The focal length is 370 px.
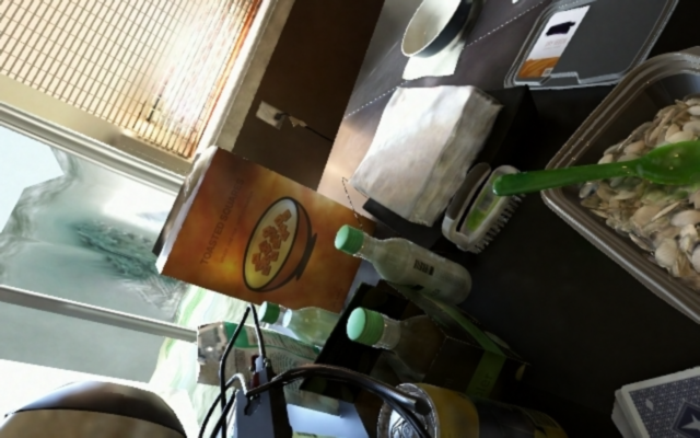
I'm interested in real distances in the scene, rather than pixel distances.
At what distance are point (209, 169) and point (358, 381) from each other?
1.214 feet

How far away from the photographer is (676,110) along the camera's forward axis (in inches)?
11.08

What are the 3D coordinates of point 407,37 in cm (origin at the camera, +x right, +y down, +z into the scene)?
(11.4, -35.8, 72.4)

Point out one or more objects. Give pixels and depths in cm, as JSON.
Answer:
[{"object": "green capped bottle", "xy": [398, 267], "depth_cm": 36.4}]

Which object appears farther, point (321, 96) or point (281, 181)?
point (321, 96)

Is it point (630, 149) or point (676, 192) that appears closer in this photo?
point (676, 192)

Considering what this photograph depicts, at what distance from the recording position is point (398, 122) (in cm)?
50.9

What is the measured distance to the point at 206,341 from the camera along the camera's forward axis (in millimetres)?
500

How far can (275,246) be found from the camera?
555 mm

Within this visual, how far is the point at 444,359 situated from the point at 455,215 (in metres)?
0.161

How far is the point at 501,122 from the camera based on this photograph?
42.4cm

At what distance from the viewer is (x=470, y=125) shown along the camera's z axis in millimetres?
421

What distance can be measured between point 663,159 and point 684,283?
8.9 centimetres

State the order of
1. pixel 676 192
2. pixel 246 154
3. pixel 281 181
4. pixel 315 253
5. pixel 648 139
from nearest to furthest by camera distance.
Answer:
pixel 676 192 < pixel 648 139 < pixel 281 181 < pixel 315 253 < pixel 246 154

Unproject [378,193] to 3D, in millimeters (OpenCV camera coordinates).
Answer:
(38, -34, 483)

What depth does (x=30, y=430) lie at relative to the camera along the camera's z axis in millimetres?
158

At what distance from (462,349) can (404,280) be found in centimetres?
10.4

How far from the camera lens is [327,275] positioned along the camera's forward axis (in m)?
0.600
